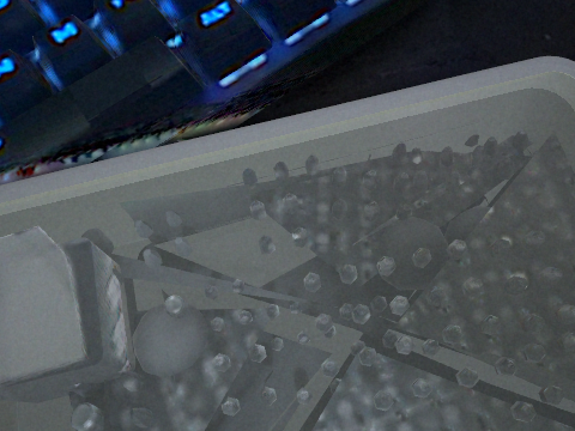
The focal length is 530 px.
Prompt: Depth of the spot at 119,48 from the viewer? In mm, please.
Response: approx. 147 mm

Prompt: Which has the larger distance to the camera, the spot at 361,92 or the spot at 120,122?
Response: the spot at 361,92

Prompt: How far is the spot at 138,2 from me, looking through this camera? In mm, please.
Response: approx. 146 mm

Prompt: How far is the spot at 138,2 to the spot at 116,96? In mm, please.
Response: approx. 29 mm

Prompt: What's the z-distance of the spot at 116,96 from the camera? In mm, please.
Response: approx. 137 mm

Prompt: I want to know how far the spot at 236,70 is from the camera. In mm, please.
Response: approx. 149 mm

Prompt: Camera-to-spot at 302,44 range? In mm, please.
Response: approx. 157 mm

